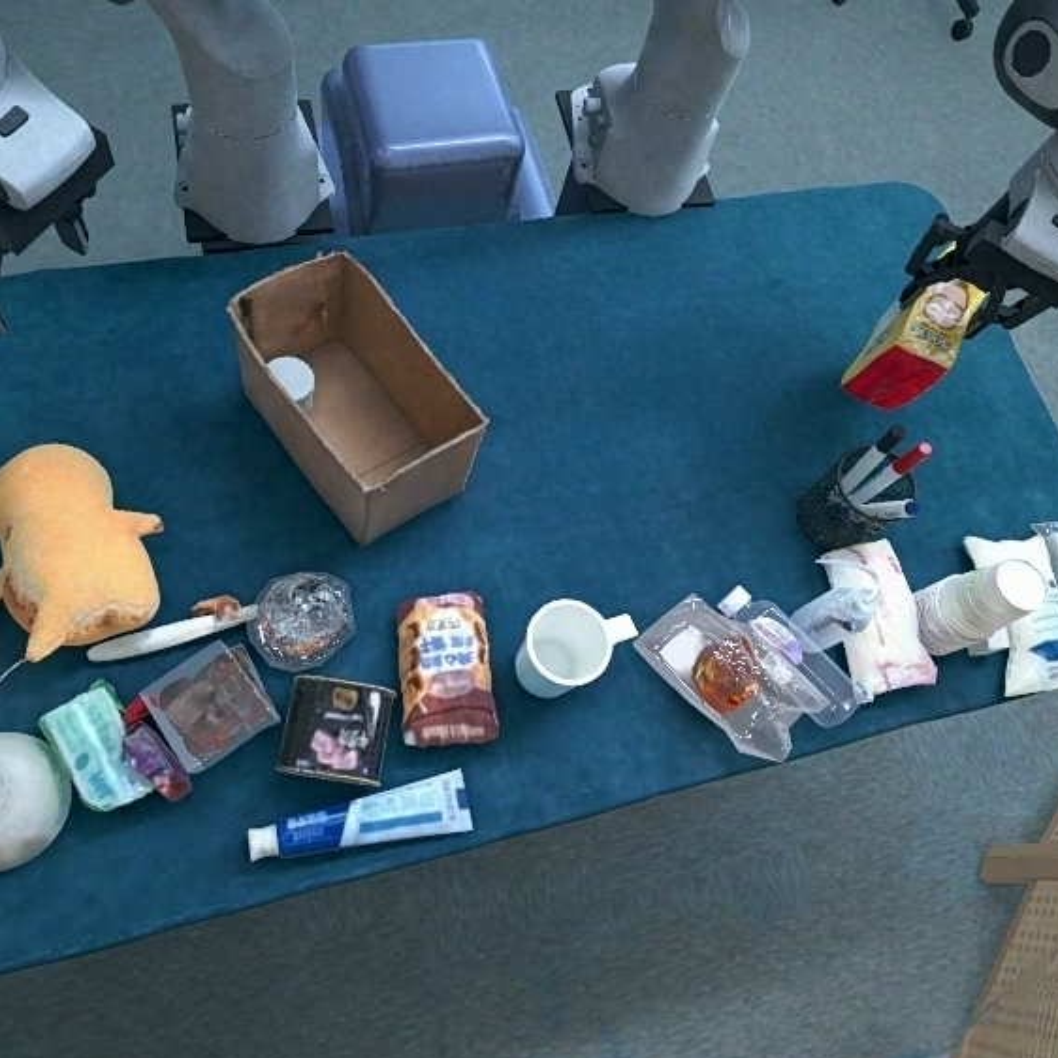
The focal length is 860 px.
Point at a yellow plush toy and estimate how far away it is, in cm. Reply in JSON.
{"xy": [70, 535], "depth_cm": 75.9}
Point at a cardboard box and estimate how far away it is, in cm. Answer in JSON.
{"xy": [324, 315], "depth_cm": 91.7}
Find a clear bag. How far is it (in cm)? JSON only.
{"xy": [729, 656], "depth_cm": 84.6}
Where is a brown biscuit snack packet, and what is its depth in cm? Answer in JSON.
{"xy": [445, 686], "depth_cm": 81.8}
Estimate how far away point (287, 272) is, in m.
0.827
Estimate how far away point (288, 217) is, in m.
1.006
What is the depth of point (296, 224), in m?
1.021
